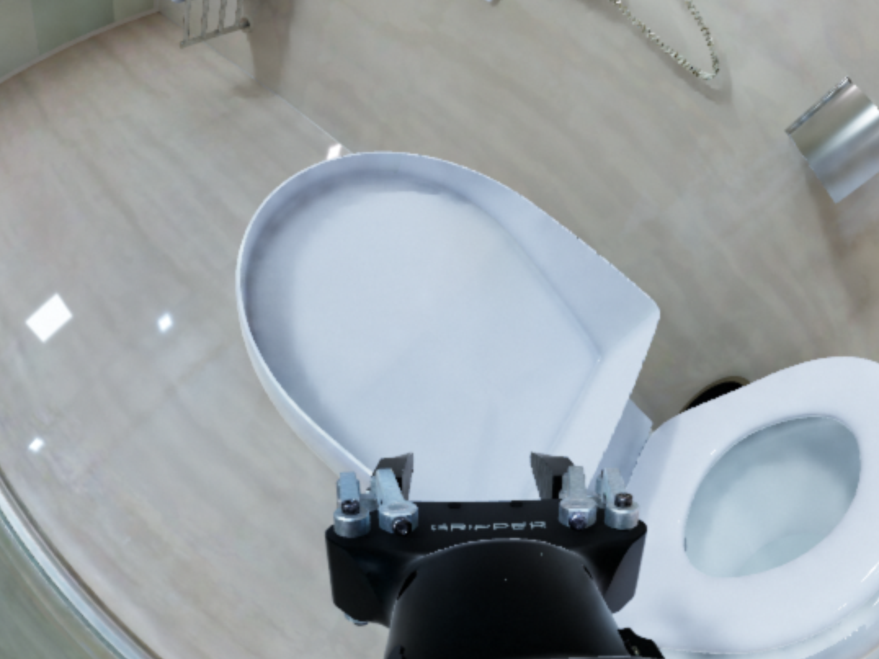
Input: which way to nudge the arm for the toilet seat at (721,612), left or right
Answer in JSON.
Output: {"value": "right"}
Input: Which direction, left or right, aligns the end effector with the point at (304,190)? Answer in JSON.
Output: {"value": "left"}
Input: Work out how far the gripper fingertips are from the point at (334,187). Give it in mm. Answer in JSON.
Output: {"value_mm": 404}
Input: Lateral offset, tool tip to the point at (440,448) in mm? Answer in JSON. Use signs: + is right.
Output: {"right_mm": -22}
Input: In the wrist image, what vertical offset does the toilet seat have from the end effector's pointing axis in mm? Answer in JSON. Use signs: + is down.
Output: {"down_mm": 175}
